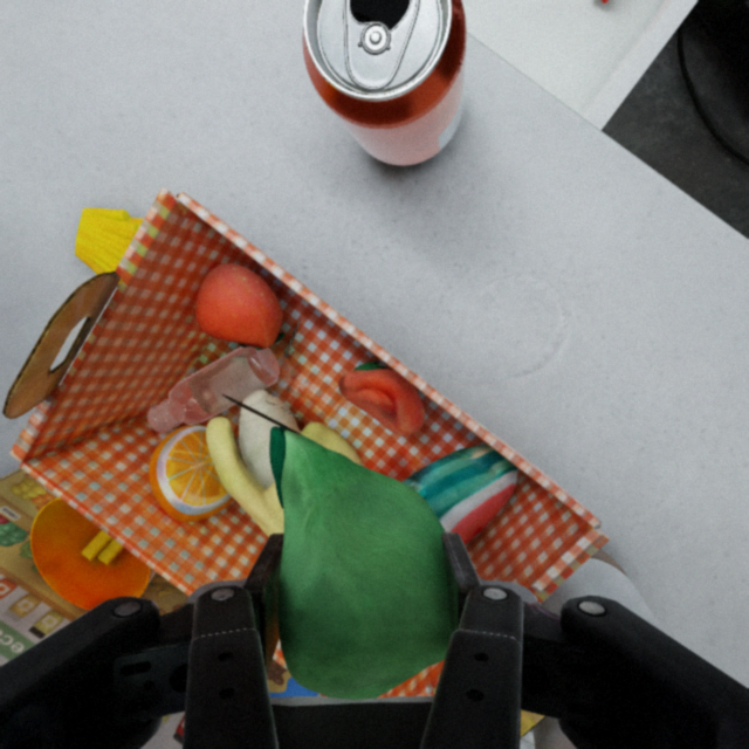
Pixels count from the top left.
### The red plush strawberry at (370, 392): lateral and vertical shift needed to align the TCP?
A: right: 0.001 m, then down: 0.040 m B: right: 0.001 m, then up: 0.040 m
B

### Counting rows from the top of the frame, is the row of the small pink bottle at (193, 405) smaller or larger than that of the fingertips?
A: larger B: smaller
B

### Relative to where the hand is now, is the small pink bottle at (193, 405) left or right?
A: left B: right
A

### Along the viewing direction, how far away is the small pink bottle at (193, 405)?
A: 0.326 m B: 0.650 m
A

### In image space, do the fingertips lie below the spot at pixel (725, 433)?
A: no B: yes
B

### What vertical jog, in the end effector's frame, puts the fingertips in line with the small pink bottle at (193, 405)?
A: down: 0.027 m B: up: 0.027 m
B

